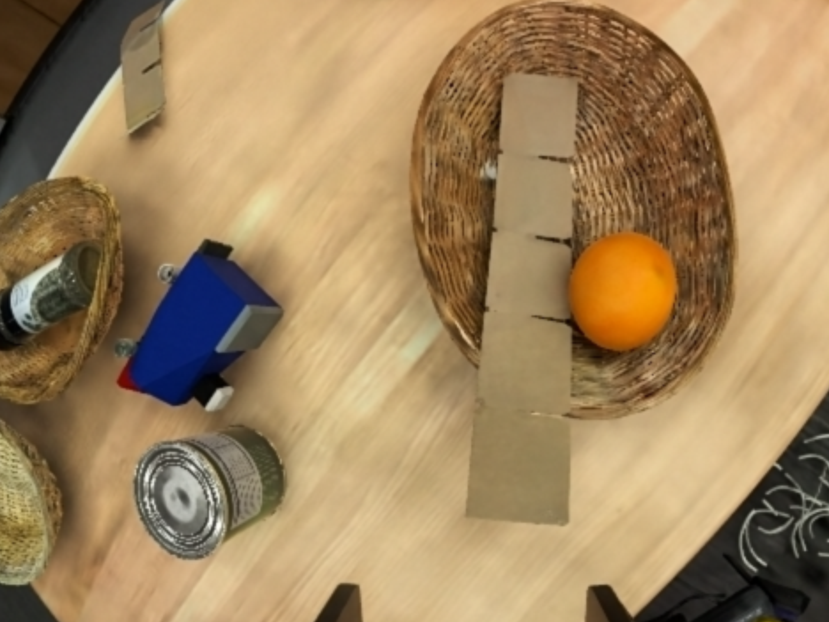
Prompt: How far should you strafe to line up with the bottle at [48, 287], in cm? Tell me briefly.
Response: It comes to 30.1 centimetres to the left.

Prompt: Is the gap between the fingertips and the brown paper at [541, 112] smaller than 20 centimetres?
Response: No

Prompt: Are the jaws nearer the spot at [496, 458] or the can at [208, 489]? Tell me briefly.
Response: I'd say the spot at [496, 458].

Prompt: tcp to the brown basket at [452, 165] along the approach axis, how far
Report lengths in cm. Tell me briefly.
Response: Approximately 12.1 centimetres.

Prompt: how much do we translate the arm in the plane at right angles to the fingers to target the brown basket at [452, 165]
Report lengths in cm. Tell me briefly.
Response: Slide 1.2 centimetres to the left and 18.3 centimetres up.

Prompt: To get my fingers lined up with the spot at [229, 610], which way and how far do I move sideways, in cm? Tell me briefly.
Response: About 18.1 centimetres to the left, I think.

